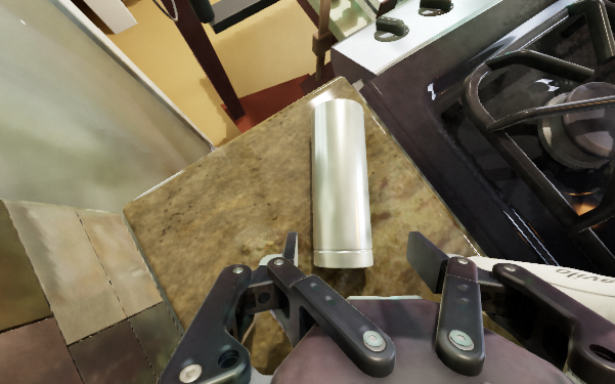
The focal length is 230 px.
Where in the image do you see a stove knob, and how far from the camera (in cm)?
[431,8], 31.4 cm

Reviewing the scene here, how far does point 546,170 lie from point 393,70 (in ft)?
0.676

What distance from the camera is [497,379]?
6.2 centimetres

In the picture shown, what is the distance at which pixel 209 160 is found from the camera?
0.261 meters

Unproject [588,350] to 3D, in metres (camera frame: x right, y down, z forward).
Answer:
(0.081, 0.046, 0.067)

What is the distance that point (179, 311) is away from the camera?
23.2cm

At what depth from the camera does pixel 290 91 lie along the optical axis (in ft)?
3.607

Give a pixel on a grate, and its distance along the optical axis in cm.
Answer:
(611, 202), 19.5 cm

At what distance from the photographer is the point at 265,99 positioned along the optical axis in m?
1.091

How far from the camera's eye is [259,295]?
108 millimetres

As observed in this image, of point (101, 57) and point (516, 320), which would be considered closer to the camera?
point (516, 320)

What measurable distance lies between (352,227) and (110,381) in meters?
0.191

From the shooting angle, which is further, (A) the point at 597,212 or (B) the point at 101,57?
(B) the point at 101,57

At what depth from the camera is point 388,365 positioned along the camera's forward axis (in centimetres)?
6.1

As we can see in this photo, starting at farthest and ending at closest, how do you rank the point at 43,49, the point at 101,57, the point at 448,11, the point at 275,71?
the point at 275,71 > the point at 101,57 > the point at 43,49 > the point at 448,11

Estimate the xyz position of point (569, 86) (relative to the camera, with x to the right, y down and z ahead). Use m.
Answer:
(0.315, -0.127, 0.280)

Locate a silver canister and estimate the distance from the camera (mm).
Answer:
(349,250), 192 mm

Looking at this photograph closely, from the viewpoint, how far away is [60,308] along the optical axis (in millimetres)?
145

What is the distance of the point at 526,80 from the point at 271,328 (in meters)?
0.414

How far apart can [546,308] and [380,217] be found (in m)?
0.163
